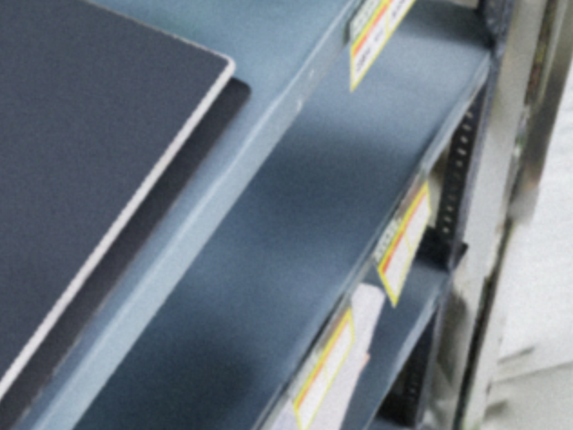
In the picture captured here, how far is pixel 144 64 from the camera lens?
2.944 feet

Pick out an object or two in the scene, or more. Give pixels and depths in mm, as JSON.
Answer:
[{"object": "price card", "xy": [399, 236], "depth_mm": 1367}]

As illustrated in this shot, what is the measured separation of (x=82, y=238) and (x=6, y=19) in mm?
159

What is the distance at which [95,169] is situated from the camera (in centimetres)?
85.6

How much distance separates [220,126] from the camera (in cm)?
89.2

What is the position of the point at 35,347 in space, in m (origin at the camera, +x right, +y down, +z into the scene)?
(-0.123, 0.065, 0.799)

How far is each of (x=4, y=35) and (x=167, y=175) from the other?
12.9 centimetres

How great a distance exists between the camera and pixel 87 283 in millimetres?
831

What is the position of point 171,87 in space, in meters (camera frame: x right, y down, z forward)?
(-0.063, -0.070, 0.888)

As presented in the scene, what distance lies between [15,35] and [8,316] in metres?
0.184

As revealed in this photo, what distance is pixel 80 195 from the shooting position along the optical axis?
2.777 ft

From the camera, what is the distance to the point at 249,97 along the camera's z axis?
90.5cm

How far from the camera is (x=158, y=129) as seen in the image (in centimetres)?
87.1

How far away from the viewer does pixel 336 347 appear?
131.1 cm
